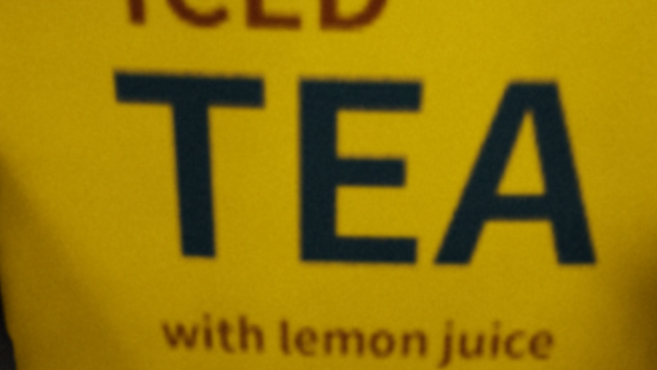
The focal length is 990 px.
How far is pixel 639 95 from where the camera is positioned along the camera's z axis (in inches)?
3.04

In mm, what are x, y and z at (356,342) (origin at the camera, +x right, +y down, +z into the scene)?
(2, 14, 84)

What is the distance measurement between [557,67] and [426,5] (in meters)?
0.011

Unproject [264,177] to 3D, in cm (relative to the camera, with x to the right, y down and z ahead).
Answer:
(-0.5, -0.1, 8.0)

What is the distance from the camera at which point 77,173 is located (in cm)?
8.0

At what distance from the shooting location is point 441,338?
84mm

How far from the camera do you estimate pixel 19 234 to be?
82 millimetres

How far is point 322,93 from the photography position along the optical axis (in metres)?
0.077

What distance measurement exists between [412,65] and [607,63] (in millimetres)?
15

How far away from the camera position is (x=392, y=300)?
0.083m

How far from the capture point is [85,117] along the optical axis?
79 millimetres

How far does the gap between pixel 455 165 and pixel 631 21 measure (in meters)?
0.017

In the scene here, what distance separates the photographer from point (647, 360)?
85mm

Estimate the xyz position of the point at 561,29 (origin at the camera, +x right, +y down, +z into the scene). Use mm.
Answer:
(17, -12, 75)

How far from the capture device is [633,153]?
0.079 m
